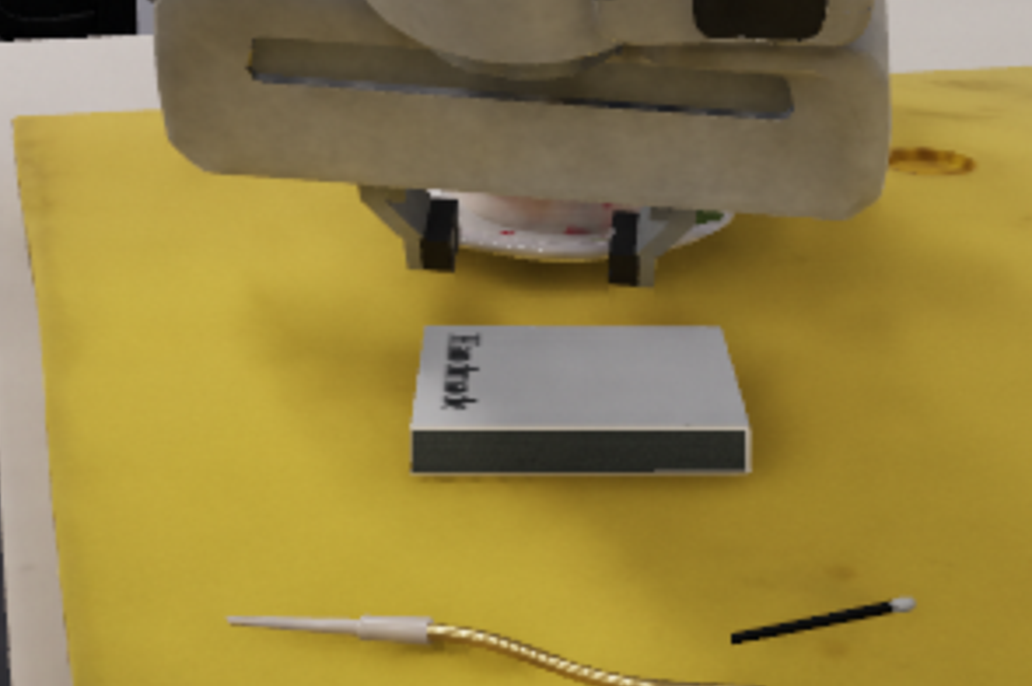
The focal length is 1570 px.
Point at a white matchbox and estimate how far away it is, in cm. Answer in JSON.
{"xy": [512, 411], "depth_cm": 40.0}
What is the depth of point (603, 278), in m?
0.52
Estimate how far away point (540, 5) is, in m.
0.36
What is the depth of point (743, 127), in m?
0.42
